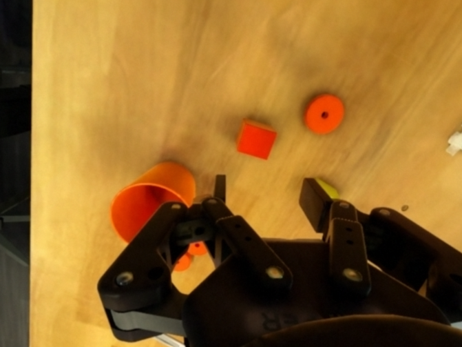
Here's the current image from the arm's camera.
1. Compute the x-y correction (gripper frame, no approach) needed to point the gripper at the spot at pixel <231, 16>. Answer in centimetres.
2.2 cm left and 11.6 cm up
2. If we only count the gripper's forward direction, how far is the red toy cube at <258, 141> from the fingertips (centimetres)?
7.1 cm
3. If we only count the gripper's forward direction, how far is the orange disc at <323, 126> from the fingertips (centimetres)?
9.3 cm
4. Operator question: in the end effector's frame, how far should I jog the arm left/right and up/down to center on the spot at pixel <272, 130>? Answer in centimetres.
2.0 cm right and 2.2 cm up
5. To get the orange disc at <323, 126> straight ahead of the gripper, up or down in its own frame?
up
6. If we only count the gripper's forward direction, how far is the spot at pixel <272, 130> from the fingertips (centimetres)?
8.1 cm
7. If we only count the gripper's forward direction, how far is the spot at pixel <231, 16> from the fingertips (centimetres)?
10.7 cm
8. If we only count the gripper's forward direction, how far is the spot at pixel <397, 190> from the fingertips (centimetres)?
9.9 cm
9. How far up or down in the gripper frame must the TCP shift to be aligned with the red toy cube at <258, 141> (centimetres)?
1.4 cm up
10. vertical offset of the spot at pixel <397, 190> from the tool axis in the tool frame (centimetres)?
5.5 cm down
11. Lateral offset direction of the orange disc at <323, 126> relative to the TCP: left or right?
right
